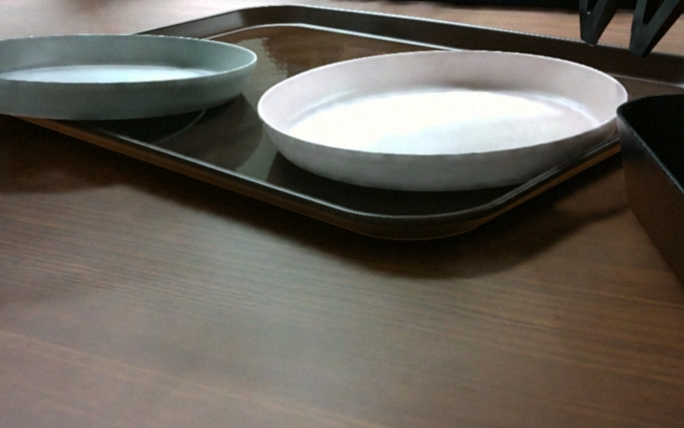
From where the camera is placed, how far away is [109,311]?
0.359 meters

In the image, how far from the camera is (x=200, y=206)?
1.475 ft

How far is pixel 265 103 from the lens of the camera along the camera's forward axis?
0.513 metres

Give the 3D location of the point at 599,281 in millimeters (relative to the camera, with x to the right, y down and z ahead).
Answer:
(94, 25, 362)

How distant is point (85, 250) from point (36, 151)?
0.146 metres

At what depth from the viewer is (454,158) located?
1.372 feet

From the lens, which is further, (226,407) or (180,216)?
(180,216)

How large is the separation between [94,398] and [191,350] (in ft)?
0.123

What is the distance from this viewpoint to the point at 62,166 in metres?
0.509

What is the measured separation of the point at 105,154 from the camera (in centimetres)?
52.4

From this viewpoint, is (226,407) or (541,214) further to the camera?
(541,214)

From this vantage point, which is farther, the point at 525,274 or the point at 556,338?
the point at 525,274

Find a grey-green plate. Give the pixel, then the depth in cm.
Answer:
(32, 71), 64.1 cm

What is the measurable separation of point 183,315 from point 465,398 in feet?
0.365

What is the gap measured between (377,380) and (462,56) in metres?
0.317

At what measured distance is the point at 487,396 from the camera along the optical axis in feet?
0.975

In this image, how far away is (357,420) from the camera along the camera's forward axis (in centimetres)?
28.9

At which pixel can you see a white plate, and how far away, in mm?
[459,112], 538 mm

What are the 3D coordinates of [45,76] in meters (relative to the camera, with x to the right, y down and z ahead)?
(-0.188, -0.088, 0.627)
